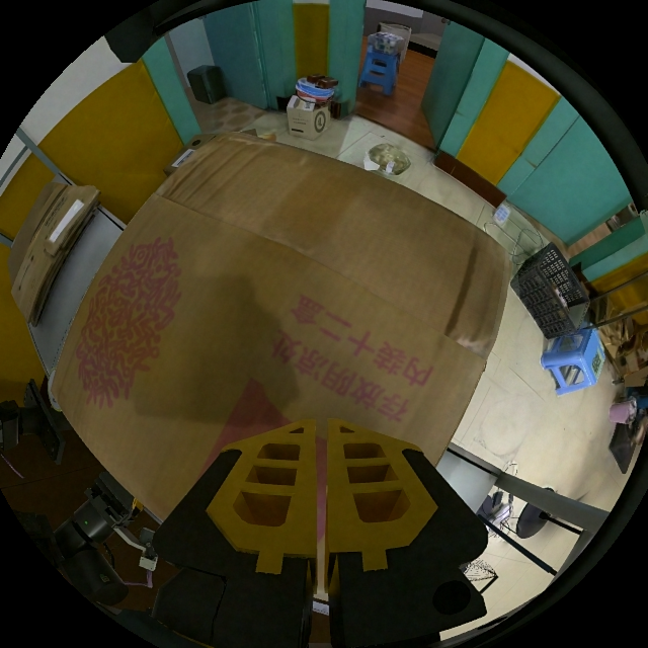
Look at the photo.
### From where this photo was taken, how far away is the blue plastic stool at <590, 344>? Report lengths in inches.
The depth is 32.8 in.

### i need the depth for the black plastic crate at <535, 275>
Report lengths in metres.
It's roughly 1.020 m from the lens.

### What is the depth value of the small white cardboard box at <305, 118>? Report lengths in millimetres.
About 1277 mm.

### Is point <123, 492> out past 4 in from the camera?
yes

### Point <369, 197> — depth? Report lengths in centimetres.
Roughly 16.4 cm from the viewpoint.

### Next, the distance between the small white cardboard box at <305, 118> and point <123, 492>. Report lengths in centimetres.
Close to 192.1 cm.

